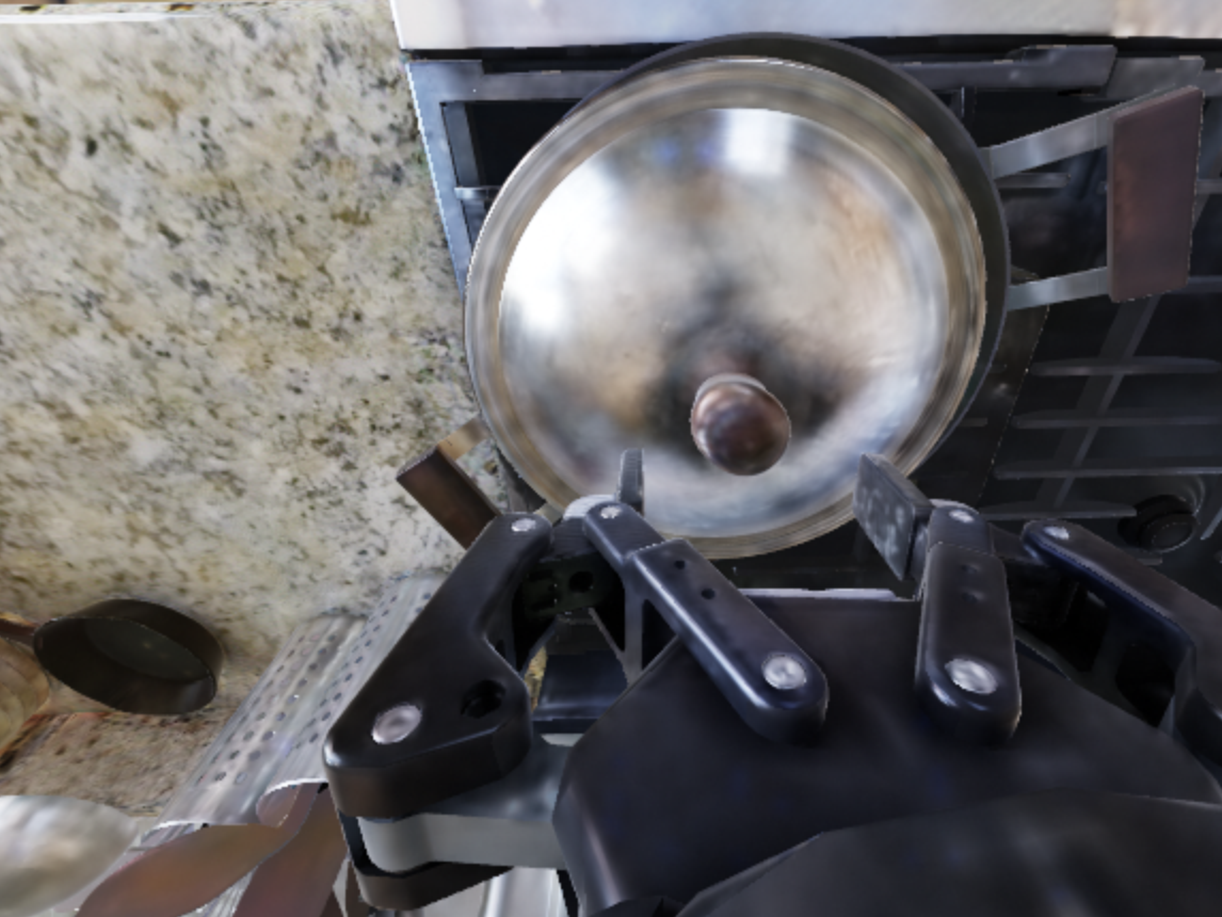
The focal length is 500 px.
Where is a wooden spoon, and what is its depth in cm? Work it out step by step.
Location: (216, 858)
Edges: (191, 832), (218, 895)
Apparent size = √((218 - 191)² + (895 - 832)²) = 69 px
Physical size ≈ 4.2 cm
Distance from the camera = focal length × physical size / apparent size = 500 × 4.2 / 69 = 30.4 cm
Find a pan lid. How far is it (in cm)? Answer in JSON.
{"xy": [721, 282], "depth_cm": 21.0}
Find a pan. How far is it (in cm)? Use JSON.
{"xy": [1163, 210], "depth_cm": 19.8}
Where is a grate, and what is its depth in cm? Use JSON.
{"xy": [1080, 419], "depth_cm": 36.8}
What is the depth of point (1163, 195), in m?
0.196
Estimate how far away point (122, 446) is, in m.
0.406
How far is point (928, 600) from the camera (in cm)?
8.3
